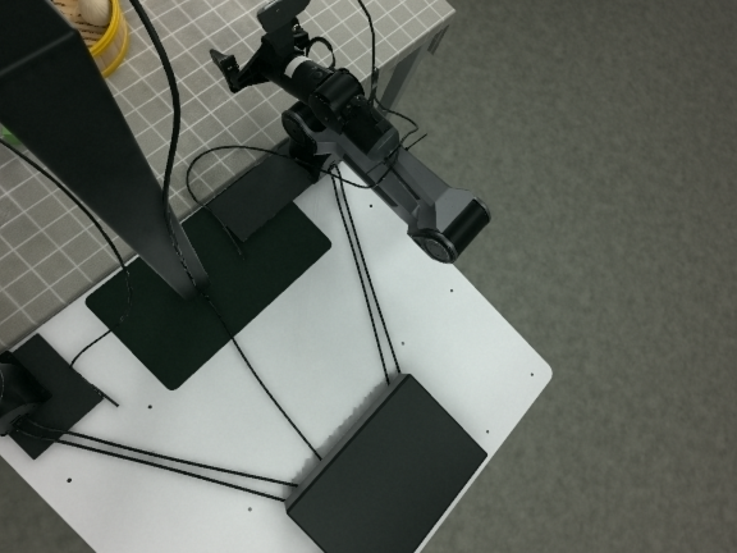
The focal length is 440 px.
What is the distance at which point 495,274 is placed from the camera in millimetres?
1708

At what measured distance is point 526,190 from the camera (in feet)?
5.974

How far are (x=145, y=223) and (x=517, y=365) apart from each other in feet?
2.289

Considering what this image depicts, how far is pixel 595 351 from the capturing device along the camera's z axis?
68.90 inches

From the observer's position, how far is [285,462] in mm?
701

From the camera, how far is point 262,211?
0.760m

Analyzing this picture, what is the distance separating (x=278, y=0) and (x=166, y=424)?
634 mm

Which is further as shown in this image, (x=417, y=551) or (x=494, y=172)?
(x=494, y=172)

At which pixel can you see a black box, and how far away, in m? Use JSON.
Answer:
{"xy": [380, 456], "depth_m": 0.685}

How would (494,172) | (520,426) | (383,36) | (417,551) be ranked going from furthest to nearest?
(494,172) > (520,426) > (383,36) > (417,551)

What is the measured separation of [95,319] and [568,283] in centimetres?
165.4

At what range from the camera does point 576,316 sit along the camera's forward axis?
1760 millimetres

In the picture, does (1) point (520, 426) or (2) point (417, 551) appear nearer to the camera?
(2) point (417, 551)

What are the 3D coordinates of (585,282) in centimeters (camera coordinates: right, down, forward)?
(88.0, 2.3, 180.2)

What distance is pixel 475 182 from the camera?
1.768 meters

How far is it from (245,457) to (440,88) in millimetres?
1622

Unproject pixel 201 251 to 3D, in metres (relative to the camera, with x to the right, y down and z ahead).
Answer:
(-0.279, -0.042, 0.729)

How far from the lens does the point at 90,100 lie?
20.9 cm
